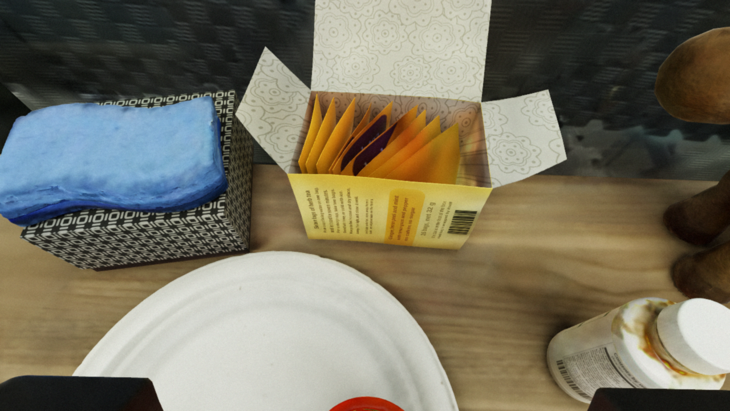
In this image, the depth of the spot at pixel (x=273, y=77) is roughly 0.20 meters.
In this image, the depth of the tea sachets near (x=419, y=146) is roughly 0.22 meters.
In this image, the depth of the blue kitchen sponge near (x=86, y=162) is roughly 0.18 meters.
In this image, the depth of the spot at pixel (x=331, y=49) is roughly 0.22 meters.
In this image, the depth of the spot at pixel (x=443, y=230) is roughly 0.22 meters.
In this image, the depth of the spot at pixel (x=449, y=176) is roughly 0.25 meters.
